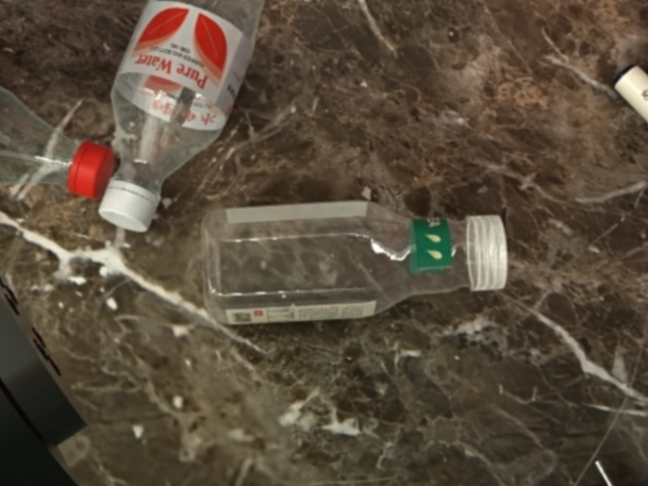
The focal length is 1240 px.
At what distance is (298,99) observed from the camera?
0.734 meters

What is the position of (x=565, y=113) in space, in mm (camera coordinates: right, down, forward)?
(142, -76, 734)

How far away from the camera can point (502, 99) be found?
0.736 metres

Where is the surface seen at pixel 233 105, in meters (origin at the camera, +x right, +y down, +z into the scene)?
(-0.053, -0.081, 0.732)

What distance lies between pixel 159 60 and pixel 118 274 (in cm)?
12.5

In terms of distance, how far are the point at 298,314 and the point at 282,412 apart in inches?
2.24

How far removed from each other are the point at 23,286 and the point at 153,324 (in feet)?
0.255

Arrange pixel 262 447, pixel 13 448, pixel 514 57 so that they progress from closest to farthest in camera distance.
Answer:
pixel 13 448, pixel 262 447, pixel 514 57

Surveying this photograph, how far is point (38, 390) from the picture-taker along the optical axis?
0.295 meters

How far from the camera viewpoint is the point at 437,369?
689 mm

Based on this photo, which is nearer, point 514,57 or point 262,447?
point 262,447

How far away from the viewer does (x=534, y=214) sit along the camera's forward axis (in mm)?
716

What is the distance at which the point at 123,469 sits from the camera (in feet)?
2.200

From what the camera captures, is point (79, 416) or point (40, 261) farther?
point (40, 261)

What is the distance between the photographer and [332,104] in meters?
0.733

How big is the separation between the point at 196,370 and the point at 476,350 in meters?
0.155

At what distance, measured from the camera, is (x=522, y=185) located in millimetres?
720

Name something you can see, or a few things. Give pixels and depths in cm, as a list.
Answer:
- clear plastic container [332, 265]: 64.8 cm
